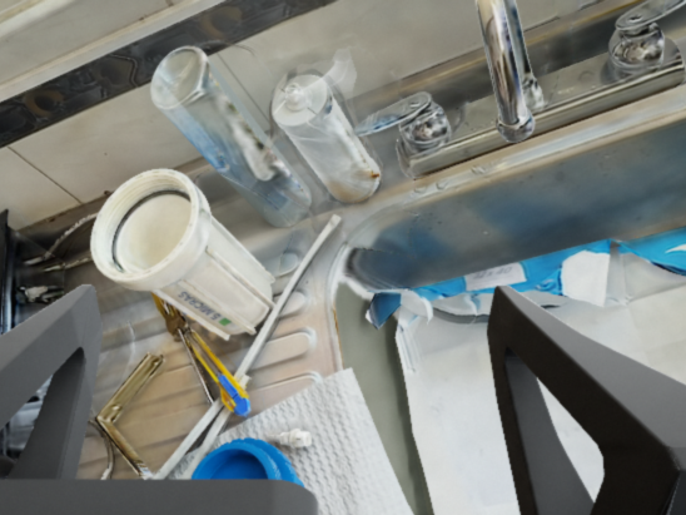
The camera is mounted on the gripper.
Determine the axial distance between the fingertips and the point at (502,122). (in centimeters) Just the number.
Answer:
36.0
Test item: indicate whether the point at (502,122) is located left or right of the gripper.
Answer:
right
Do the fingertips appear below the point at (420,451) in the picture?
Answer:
no
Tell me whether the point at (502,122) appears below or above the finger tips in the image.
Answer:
above
